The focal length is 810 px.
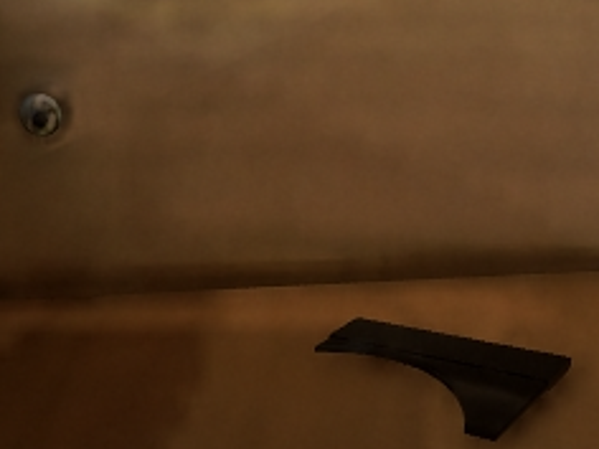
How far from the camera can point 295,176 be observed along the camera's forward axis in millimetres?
172

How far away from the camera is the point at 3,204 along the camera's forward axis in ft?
0.596

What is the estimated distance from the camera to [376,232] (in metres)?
0.174

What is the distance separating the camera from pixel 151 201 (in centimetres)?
17.8

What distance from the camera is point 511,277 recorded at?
0.565ft

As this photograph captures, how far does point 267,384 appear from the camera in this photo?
0.458 ft

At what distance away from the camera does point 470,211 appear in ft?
0.558

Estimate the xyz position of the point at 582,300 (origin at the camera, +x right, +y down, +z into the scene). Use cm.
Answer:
(5.5, 1.5, 15.8)

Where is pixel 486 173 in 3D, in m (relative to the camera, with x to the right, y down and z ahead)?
(0.039, -0.011, 0.167)

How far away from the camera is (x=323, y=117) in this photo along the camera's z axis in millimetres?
168

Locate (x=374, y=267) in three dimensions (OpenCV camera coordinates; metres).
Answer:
(0.016, 0.009, 0.176)

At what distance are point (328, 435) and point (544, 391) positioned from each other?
3.4 cm

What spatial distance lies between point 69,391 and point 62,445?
0.017m

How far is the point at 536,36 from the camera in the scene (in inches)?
6.20
